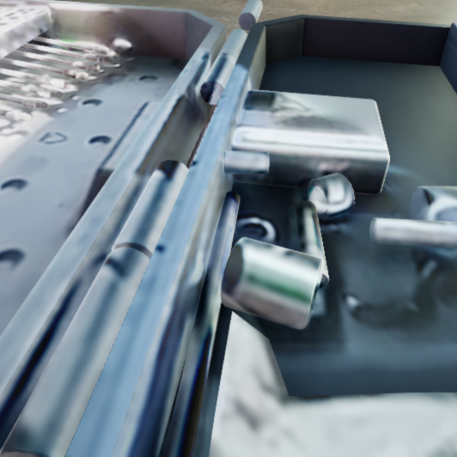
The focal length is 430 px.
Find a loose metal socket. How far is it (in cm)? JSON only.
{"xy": [339, 189], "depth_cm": 19.1}
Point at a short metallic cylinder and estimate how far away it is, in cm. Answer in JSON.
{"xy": [247, 269], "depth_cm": 14.3}
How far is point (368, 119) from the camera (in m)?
0.235
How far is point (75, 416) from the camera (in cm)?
9.4
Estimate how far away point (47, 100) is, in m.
0.318
